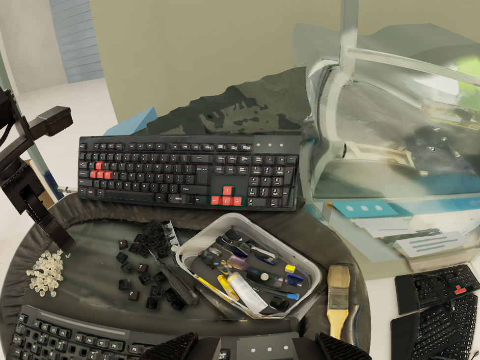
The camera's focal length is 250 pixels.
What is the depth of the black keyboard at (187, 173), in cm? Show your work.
True size ≈ 12.8 cm
Endpoints: (187, 207), (189, 134)
Size in pixels = √((189 - 187)² + (207 - 134)²) = 73 px
Distance from the camera = focal length × true size / size in pixels = 250 × 12.8 / 73 = 43.8 cm
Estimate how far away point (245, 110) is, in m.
0.517
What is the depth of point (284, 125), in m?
0.553
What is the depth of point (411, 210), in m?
0.565
